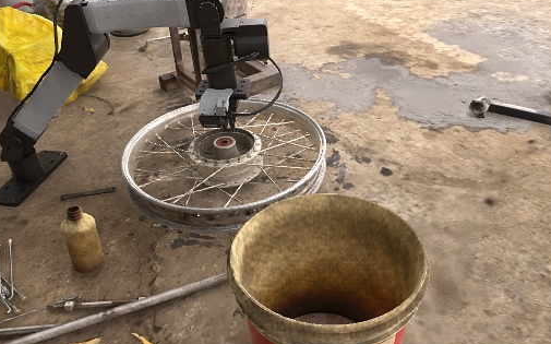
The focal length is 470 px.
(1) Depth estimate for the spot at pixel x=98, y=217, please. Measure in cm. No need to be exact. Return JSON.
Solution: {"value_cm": 96}
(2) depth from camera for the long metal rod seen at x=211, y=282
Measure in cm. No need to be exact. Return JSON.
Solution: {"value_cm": 76}
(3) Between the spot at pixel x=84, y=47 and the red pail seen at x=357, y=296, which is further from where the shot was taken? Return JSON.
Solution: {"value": "spot at pixel x=84, y=47"}
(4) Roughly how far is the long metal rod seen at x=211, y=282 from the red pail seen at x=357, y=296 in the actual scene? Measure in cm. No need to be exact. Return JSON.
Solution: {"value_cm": 25}
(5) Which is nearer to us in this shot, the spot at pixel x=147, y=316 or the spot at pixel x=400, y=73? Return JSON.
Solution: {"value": "spot at pixel x=147, y=316"}
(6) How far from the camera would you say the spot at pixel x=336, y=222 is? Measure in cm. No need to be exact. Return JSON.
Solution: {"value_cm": 61}
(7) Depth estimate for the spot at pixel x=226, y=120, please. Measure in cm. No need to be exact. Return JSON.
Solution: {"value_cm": 100}
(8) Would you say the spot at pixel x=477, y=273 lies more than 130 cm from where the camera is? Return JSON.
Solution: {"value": false}
